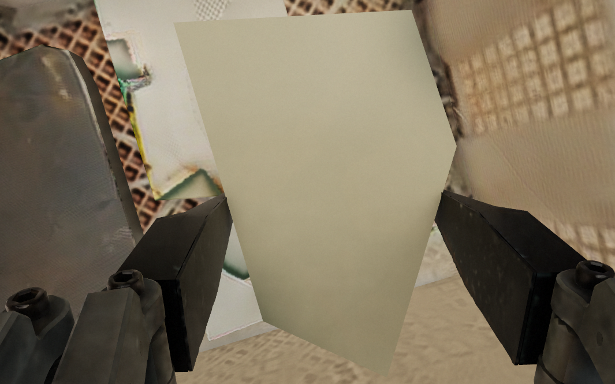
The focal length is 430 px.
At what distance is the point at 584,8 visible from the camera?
0.207 metres

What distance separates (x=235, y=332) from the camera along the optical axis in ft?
1.164

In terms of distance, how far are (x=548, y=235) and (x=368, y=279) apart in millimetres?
54

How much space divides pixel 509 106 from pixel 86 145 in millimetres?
297

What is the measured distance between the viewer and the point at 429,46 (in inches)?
13.77

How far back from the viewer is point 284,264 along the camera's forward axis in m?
0.125

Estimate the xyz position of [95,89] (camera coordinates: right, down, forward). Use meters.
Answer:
(-0.160, -0.077, 0.323)

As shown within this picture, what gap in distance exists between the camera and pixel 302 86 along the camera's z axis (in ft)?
0.378

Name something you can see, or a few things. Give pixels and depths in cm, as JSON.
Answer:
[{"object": "pale grey-green plate", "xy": [334, 207], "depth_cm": 12.2}]

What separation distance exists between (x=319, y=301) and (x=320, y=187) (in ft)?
0.113

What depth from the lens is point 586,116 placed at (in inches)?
8.81

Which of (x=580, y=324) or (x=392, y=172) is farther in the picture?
(x=392, y=172)

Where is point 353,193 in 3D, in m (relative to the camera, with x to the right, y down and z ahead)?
(0.013, 0.000, 0.121)

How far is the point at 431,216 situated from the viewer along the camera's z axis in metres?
0.123

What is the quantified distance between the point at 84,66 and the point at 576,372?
1.157 ft

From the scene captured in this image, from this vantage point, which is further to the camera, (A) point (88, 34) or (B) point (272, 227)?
(A) point (88, 34)

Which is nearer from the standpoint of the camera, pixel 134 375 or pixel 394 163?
pixel 134 375

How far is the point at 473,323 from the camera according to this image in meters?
0.289
